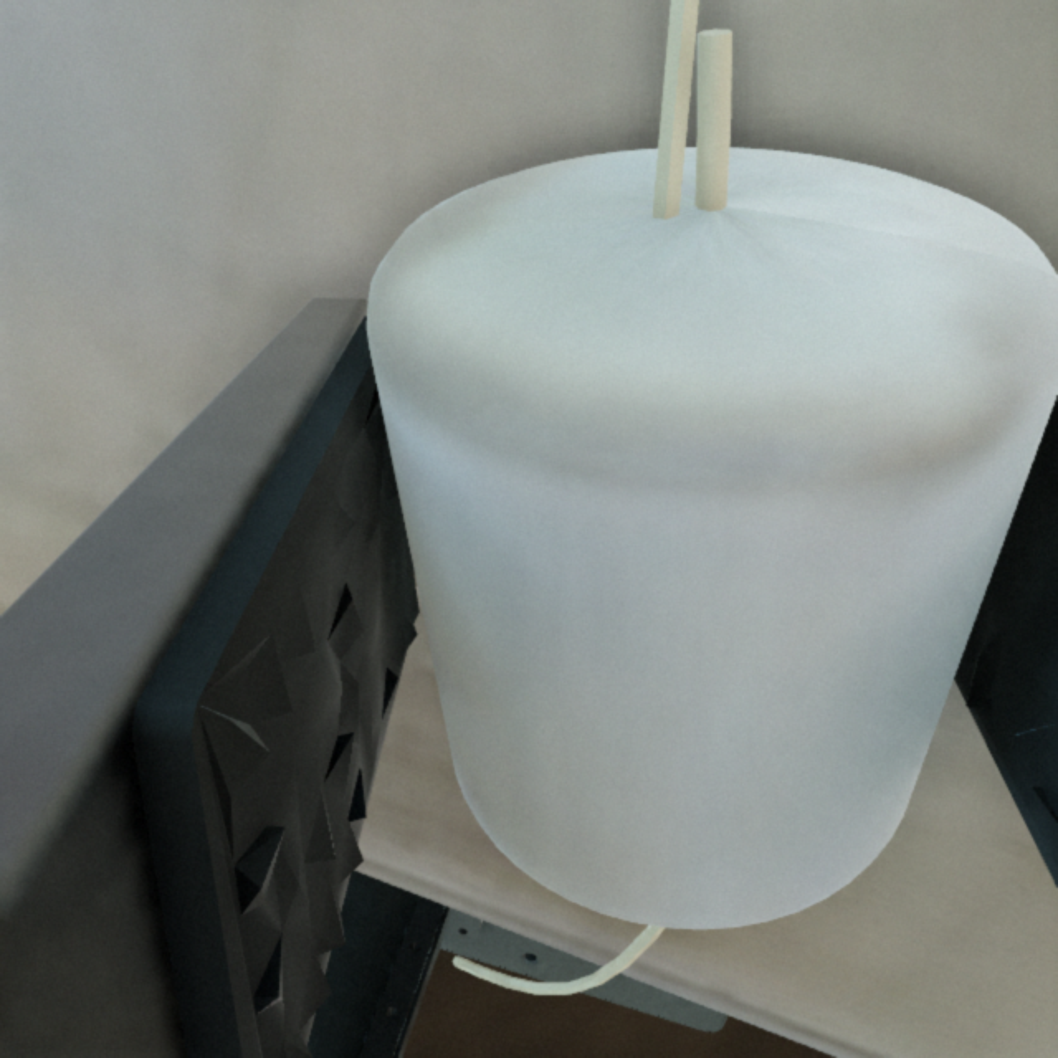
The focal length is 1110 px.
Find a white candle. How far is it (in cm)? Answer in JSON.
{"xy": [713, 516], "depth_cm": 4.9}
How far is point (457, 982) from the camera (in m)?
1.41
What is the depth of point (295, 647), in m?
0.05
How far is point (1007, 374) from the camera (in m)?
0.05
